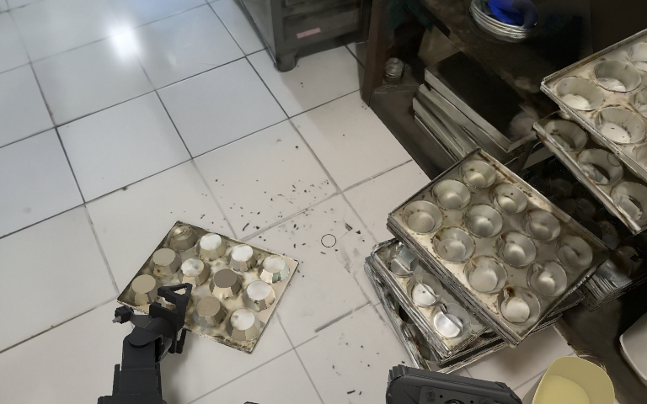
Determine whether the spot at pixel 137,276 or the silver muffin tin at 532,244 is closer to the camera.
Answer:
The silver muffin tin at 532,244
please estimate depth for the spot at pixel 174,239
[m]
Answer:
Roughly 1.329 m
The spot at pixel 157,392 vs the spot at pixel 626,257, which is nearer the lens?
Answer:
The spot at pixel 157,392
